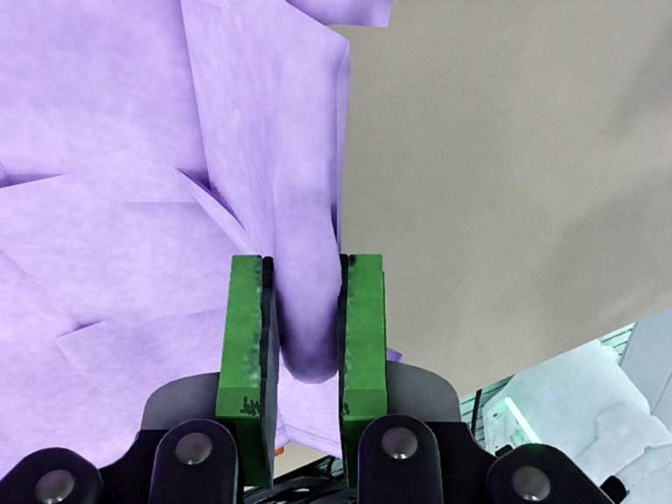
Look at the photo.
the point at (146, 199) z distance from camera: 21.9 centimetres
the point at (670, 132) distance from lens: 39.3 centimetres
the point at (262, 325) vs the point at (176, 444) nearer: the point at (176, 444)
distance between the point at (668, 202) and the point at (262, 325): 39.3 centimetres
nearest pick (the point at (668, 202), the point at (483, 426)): the point at (668, 202)
